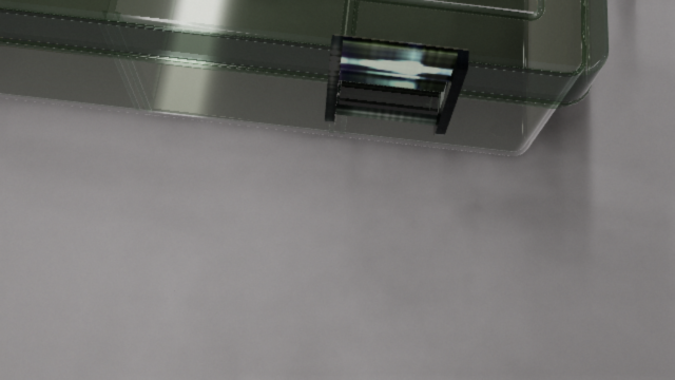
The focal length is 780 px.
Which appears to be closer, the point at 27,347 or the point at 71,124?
the point at 27,347

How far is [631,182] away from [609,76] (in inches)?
1.18

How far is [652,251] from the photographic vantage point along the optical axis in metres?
0.19

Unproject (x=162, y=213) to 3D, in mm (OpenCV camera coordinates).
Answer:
(-41, 6, 185)

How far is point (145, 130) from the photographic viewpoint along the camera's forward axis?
0.634 feet

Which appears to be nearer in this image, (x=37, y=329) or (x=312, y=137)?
(x=37, y=329)

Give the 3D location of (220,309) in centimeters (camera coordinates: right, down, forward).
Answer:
(-2.6, 2.7, 17.7)

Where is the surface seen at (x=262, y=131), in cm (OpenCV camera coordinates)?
(-1.9, -1.5, 19.5)

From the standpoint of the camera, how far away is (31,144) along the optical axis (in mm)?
190

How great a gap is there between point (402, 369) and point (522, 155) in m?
0.06

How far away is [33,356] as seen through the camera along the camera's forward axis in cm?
17.2

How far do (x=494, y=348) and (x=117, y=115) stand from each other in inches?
4.21

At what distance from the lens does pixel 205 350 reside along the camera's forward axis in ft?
0.57

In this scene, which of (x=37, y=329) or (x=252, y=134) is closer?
(x=37, y=329)

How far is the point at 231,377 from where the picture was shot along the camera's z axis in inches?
6.77

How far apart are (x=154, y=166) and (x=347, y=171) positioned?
0.05m

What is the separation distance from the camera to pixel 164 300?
0.583ft

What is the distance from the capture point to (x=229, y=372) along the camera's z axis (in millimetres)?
172

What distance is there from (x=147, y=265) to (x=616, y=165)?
0.12m

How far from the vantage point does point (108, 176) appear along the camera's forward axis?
0.617 ft

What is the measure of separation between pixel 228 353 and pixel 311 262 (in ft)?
0.09
